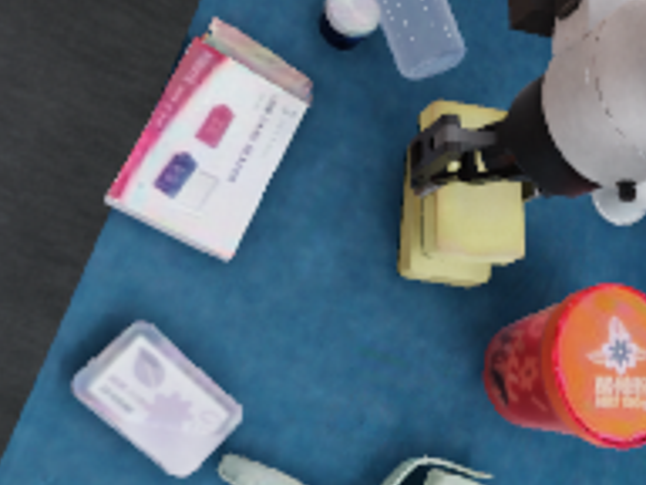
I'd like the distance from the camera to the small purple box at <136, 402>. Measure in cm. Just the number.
51.1
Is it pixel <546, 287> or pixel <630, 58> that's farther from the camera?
pixel <546, 287>
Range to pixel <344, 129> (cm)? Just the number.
62.7
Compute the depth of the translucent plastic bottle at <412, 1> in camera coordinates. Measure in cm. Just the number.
60.7
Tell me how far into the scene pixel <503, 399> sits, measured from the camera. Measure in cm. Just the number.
59.4
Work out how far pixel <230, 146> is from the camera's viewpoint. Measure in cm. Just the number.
57.7
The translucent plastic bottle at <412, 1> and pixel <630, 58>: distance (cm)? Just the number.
29.2
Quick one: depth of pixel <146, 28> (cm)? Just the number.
139.8
